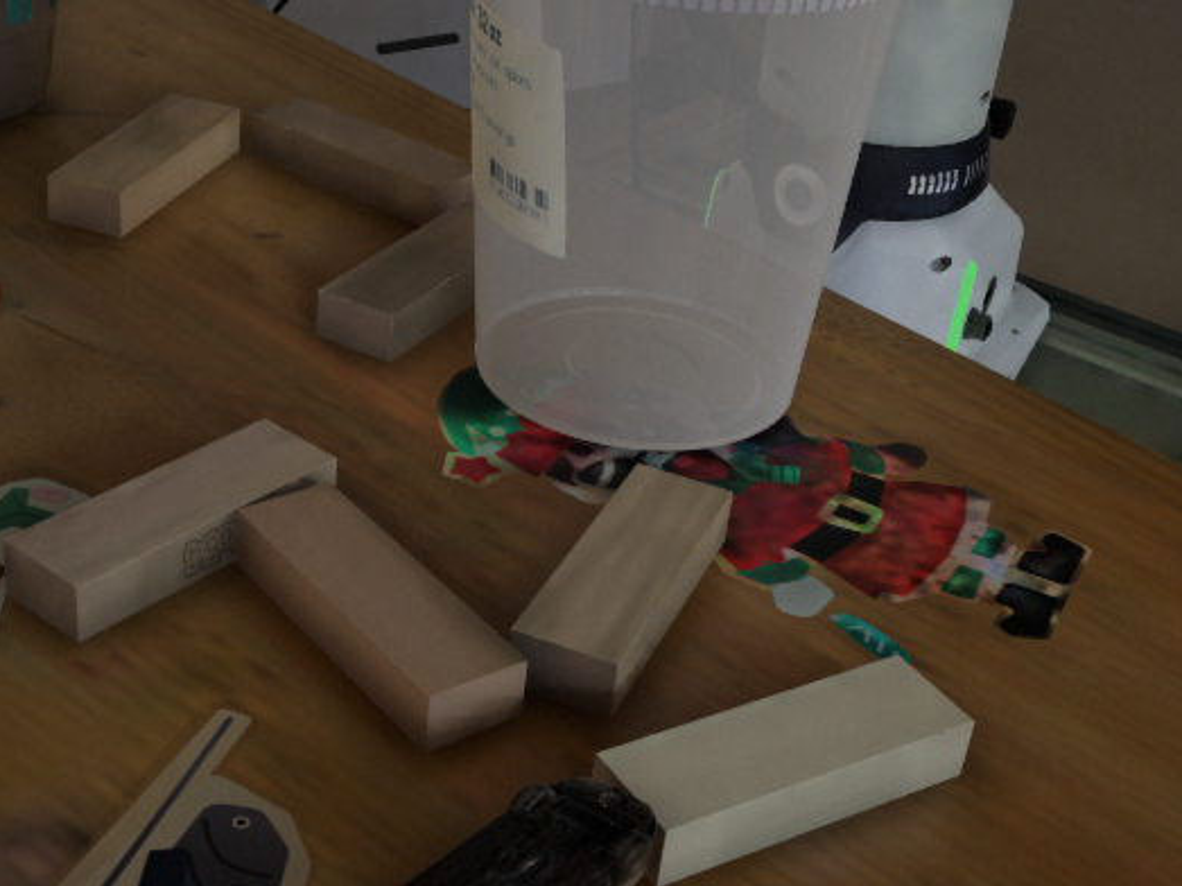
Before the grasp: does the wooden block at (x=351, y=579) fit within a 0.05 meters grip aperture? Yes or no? yes
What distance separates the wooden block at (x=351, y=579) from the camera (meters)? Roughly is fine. 0.42
